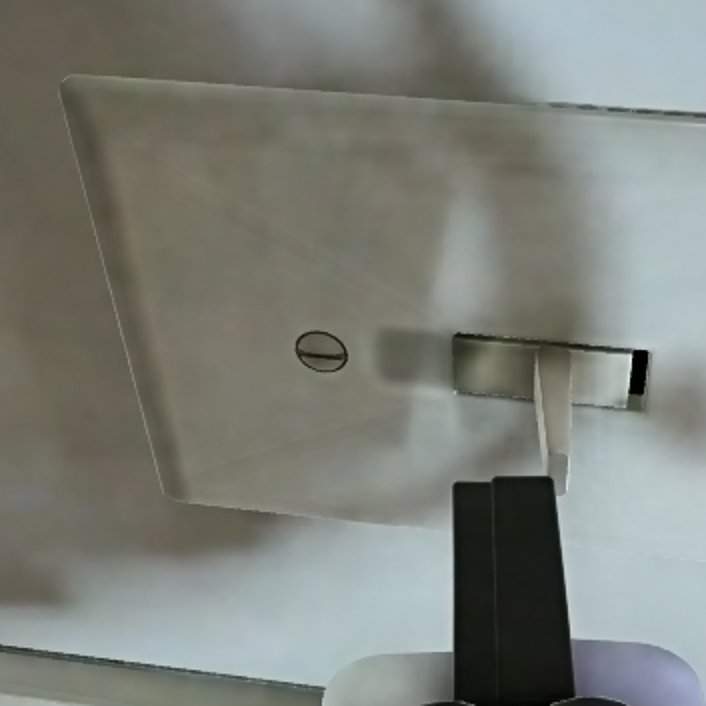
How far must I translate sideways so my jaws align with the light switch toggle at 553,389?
right 0.2 inches

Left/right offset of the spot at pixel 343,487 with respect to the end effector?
left 0.9 inches

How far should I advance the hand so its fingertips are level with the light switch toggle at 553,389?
0.5 inches

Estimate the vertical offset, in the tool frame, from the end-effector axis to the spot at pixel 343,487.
down 0.5 inches

